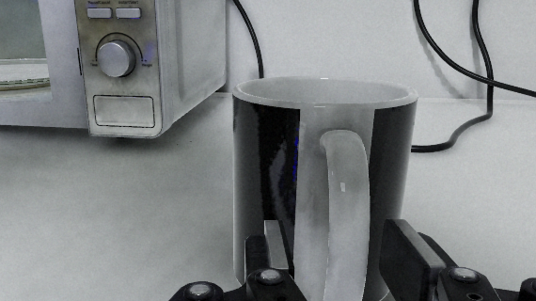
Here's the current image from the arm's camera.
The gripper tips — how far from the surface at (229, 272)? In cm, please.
8.7 cm
